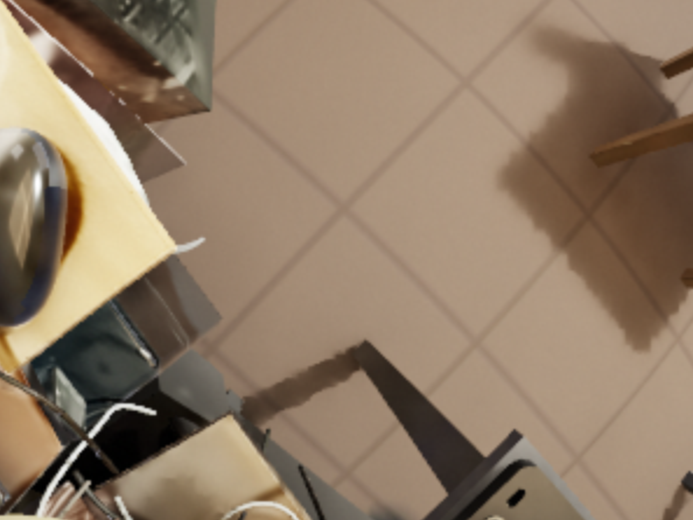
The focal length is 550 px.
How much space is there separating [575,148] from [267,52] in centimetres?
71.2

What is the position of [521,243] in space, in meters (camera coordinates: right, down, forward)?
(0.384, -0.044, 1.177)

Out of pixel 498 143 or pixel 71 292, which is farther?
pixel 498 143

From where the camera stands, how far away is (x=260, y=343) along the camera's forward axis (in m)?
1.12

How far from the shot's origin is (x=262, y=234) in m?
1.12

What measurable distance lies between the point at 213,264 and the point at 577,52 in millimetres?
986

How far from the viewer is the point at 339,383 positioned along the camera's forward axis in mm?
1132

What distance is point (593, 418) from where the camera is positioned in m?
1.19

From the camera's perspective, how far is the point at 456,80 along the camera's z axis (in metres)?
1.17

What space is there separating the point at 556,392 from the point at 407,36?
854mm

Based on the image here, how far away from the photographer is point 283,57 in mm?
1131

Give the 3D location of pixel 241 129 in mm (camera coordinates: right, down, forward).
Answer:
(-211, -276, 1120)

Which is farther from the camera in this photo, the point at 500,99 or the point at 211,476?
the point at 500,99

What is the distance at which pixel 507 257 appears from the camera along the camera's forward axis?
1173 mm

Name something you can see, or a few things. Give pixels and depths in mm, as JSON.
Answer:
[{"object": "black mouse", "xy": [10, 236], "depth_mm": 238}]

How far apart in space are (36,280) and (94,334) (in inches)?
7.52

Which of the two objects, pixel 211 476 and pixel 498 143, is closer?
pixel 211 476

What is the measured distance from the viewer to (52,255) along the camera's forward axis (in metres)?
0.26
